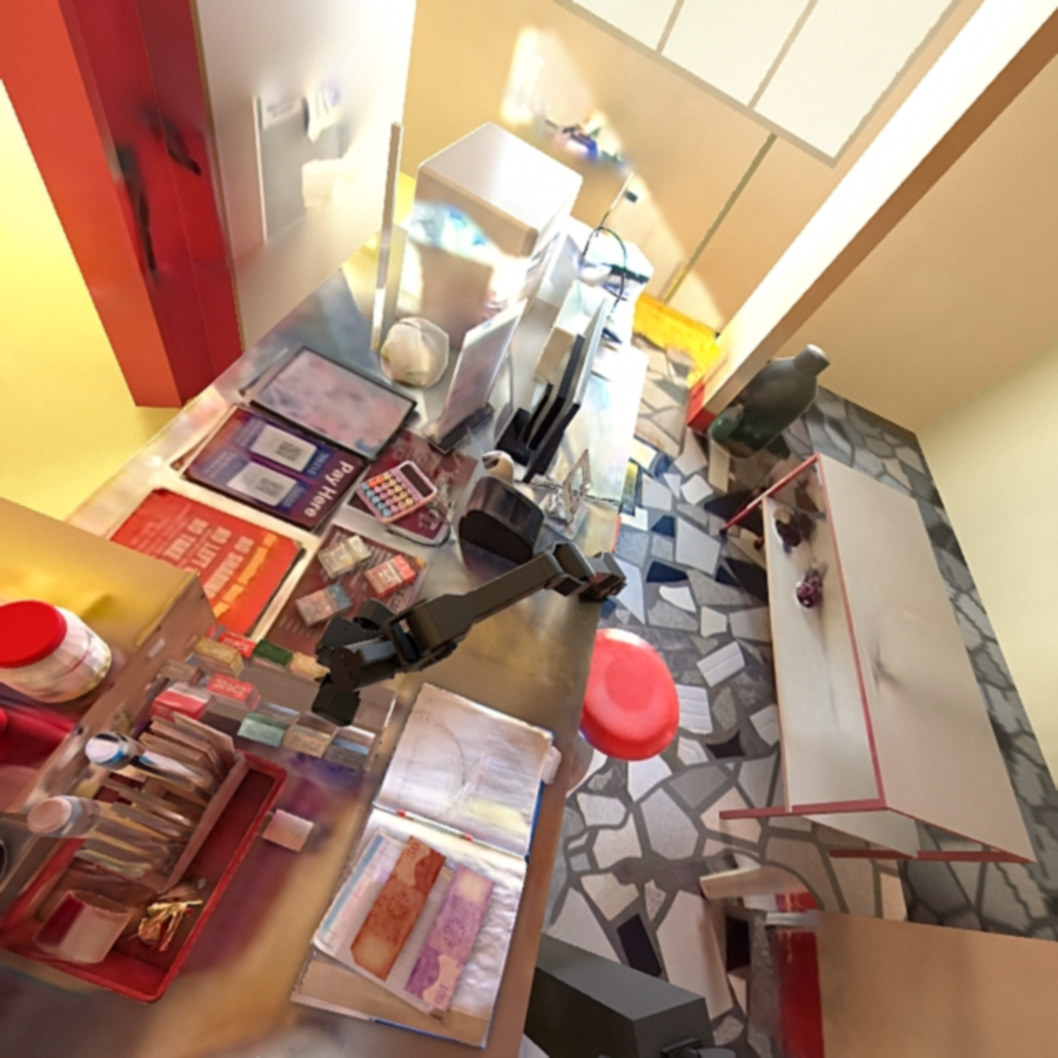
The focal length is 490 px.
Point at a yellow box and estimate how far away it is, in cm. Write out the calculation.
Position in the image: (204, 652)
Edge pixels: (193, 649), (243, 667)
Apparent size = √((243 − 193)² + (667 − 649)²) = 53 px
True size ≈ 8.4 cm
Depth = focal length × true size / apparent size = 490 × 8.4 / 53 = 77.7 cm
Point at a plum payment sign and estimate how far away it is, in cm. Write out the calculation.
Position in the image: (261, 473)
Edge pixels: (208, 442), (340, 498)
Apparent size = √((340 − 208)² + (498 − 442)²) = 143 px
True size ≈ 28.6 cm
Depth = focal length × true size / apparent size = 490 × 28.6 / 143 = 98.0 cm
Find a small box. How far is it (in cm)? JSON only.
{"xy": [327, 599], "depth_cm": 90.7}
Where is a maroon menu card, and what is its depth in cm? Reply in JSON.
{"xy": [413, 447], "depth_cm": 119.2}
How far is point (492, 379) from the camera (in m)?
1.25
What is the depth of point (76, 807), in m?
0.52
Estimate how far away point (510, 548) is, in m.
1.09
